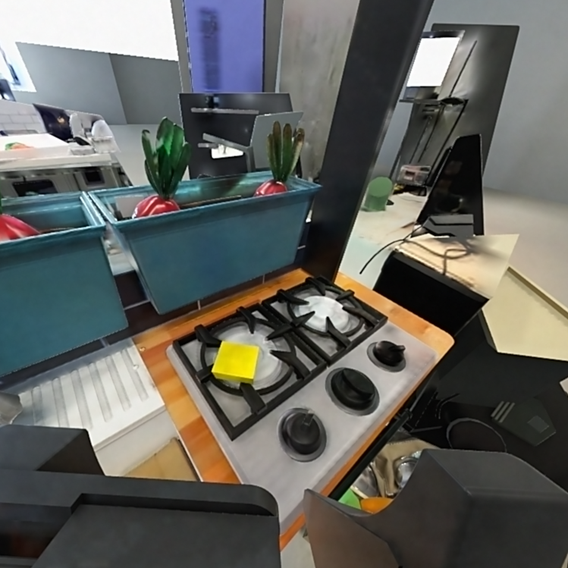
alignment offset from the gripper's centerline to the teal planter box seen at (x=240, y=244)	2.1 centimeters to the left, 15.7 centimeters up
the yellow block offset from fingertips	1.3 centimeters to the left, 3.8 centimeters up, 10.6 centimeters forward
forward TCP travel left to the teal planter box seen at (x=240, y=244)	19.4 centimeters
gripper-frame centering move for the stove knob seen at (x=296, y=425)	3.9 centimeters to the right, 1.6 centimeters down
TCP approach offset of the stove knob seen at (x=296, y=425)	8.1 centimeters
